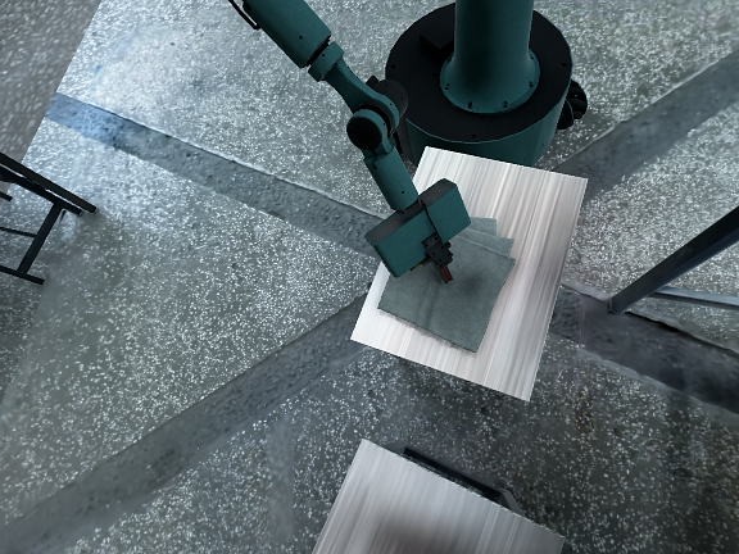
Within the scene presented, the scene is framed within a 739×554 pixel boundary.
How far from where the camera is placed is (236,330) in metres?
1.250

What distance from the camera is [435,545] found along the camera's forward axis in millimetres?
583

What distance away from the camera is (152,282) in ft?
4.501

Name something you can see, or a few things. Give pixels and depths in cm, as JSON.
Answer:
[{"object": "light wooden stool", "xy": [518, 339], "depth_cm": 64.7}]

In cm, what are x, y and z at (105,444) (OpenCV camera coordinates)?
(-75.9, 48.5, 122.0)

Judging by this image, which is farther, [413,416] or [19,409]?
[19,409]

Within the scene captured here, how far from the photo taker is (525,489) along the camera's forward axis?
3.109 feet

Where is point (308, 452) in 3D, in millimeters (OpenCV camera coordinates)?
(-158, 464, 1088)

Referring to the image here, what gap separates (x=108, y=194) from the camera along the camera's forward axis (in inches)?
60.78

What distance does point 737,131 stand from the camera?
1109 mm

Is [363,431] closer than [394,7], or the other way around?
[363,431]

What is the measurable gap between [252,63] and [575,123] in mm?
1213

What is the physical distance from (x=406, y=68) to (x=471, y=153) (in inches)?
12.30

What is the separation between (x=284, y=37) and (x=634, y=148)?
1.118m

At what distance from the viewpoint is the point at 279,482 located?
107.9 centimetres

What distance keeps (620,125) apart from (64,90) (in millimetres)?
2153

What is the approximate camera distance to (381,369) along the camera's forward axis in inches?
43.97
